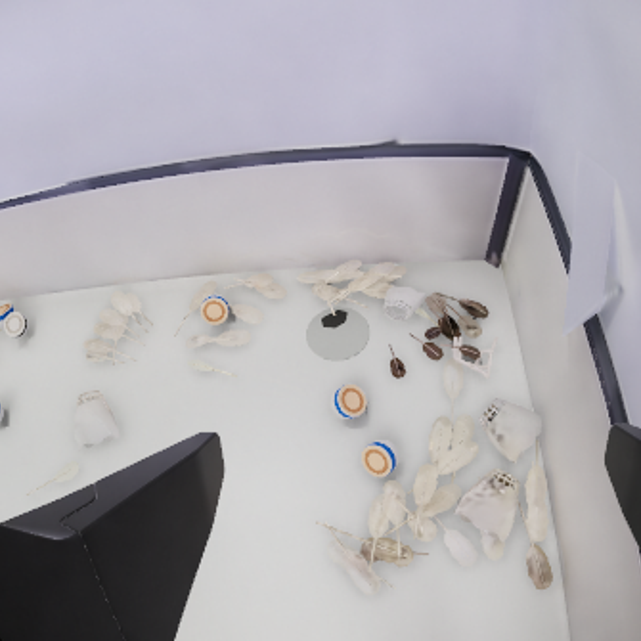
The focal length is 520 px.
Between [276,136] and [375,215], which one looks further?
[375,215]

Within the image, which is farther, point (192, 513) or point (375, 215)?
point (375, 215)

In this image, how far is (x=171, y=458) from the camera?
0.092 m

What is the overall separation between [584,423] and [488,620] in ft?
0.520

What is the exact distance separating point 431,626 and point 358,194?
1.144 feet

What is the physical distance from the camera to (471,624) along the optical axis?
31.3 centimetres

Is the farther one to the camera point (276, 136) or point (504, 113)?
point (276, 136)

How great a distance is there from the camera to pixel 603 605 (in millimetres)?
249

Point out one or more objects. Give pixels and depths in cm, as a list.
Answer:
- plastic skirt [500, 498]: 34.4 cm

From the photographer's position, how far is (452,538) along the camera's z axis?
34.8cm

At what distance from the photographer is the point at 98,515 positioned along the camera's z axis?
0.067 metres

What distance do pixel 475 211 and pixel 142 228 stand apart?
1.006 ft

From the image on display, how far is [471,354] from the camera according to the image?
42.3cm

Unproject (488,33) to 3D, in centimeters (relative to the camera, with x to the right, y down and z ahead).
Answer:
(10.6, -19.9, 30.6)

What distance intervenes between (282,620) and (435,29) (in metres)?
0.426

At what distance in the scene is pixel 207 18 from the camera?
30.7 cm

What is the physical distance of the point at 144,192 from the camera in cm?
43.7

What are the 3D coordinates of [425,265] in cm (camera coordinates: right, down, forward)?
(10.2, -5.5, 50.3)
